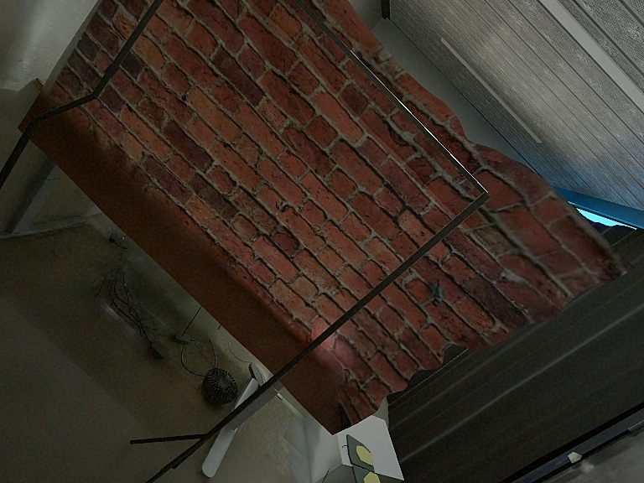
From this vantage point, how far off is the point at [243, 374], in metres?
2.26
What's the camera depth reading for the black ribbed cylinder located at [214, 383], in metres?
1.92
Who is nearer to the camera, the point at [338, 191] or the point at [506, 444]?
point at [338, 191]
